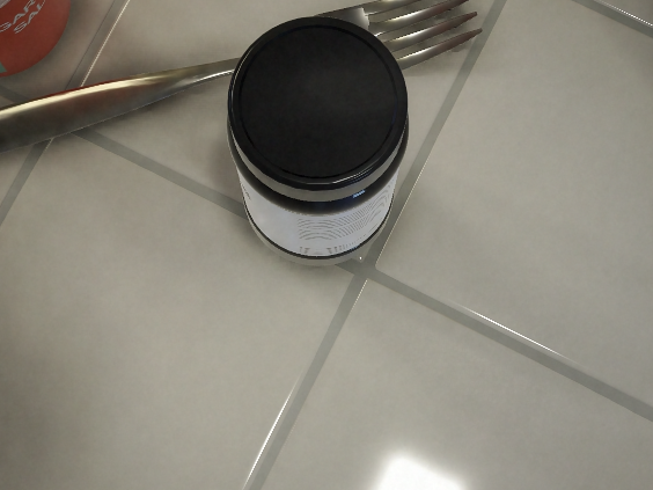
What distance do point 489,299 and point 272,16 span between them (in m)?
0.110

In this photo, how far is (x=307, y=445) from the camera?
0.418m

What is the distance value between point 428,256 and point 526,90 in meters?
0.060

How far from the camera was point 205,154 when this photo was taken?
0.433 m

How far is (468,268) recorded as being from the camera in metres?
0.427

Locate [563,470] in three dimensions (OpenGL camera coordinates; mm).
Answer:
(70, -67, -417)

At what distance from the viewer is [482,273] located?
0.427 metres

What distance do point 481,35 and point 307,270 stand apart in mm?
92

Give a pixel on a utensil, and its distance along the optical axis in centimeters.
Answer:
(60, 121), 42.6 centimeters

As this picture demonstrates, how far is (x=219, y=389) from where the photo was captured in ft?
1.381

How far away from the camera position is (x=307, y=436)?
1.373ft

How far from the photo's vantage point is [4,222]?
1.409ft

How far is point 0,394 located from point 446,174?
0.149 m

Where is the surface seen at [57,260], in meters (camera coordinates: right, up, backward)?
(-0.081, -0.005, -0.427)

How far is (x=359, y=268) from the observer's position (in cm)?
42.8
